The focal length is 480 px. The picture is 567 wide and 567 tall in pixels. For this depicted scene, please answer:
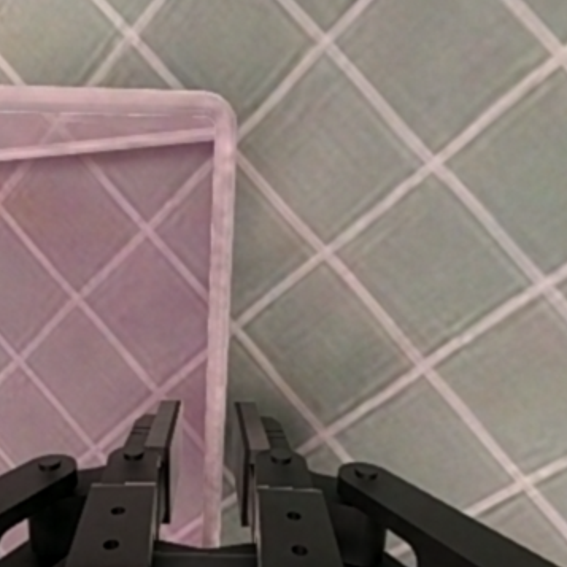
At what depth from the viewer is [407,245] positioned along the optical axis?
0.505ft

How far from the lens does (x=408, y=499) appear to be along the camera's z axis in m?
0.098

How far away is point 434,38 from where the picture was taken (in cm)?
14.8

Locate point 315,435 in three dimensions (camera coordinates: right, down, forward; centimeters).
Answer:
(0.9, 5.4, 16.3)

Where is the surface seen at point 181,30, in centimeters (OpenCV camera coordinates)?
(-3.4, -7.6, 15.4)

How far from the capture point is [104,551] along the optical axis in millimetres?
63

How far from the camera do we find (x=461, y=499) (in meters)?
0.160

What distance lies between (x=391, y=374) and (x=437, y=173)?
6.1cm

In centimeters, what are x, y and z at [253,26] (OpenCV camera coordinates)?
(-1.2, -7.4, 15.2)

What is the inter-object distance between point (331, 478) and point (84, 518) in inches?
2.40

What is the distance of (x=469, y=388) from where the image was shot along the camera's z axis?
156mm

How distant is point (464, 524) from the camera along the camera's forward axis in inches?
3.58

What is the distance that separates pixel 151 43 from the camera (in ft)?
0.509

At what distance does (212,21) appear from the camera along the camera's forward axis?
6.02 inches
